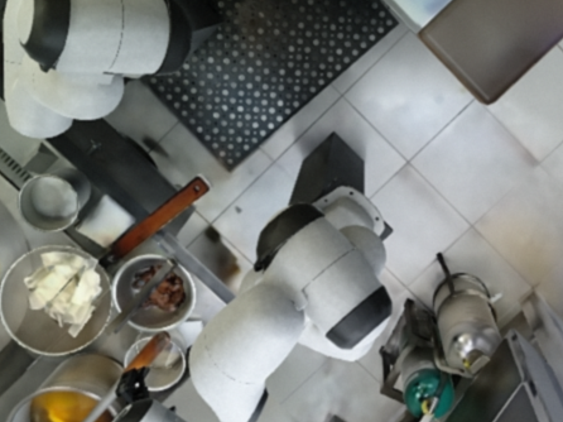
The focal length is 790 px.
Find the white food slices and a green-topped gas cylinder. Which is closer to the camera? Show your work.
White food slices: pixel (65, 274), depth ≈ 172.3 cm
Green-topped gas cylinder: pixel (417, 377), depth ≈ 221.4 cm
Compare the depths: 172.3 < 221.4
Closer: white food slices
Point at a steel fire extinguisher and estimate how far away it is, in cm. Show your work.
Position in the image: (470, 330)
Edges: (433, 349), (495, 325)
Span in the image = √((495 - 433)² + (349 - 325)²) = 66 px
Real span ≈ 19.3 cm
Depth = focal length · real span / span in the image = 790 · 19.3 / 66 = 231.0 cm
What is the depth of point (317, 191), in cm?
185.1
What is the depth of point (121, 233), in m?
1.709
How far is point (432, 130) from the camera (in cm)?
252.1
